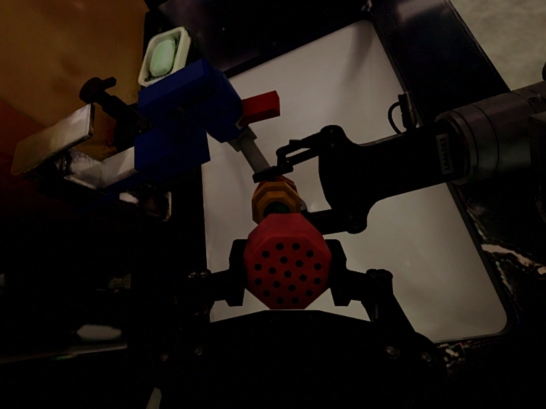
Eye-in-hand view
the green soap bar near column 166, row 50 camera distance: 0.489 m.
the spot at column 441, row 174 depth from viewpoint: 0.205 m.
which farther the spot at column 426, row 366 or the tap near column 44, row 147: The tap near column 44, row 147.
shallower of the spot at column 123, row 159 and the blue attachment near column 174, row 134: The blue attachment near column 174, row 134.
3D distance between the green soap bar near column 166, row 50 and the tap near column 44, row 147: 0.326 m.
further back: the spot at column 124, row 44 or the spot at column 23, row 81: The spot at column 124, row 44.
